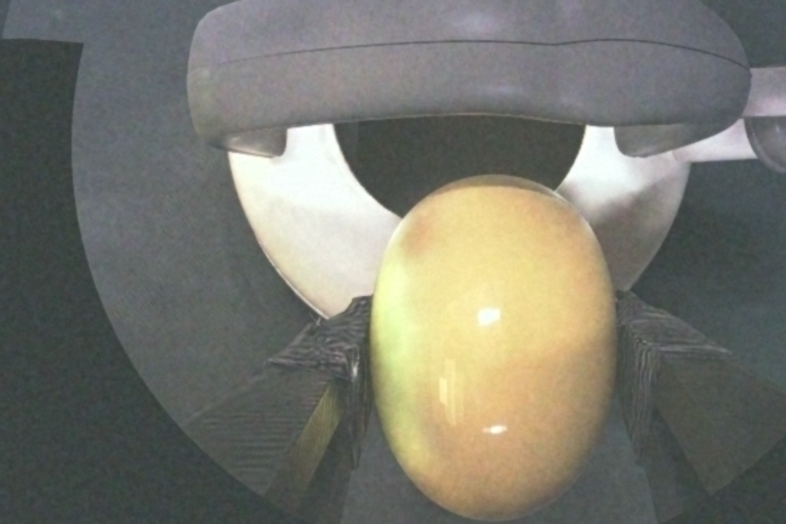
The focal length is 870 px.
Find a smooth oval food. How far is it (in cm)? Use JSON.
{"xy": [488, 370], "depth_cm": 12.9}
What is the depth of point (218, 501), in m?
0.017
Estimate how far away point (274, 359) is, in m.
0.133
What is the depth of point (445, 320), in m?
0.132
